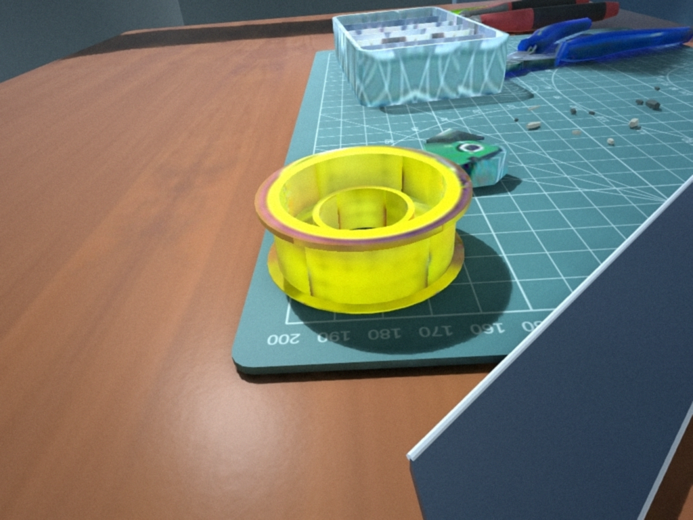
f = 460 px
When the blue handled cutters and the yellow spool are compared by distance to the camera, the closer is the yellow spool.
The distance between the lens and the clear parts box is 20cm.
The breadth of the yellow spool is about 4cm.
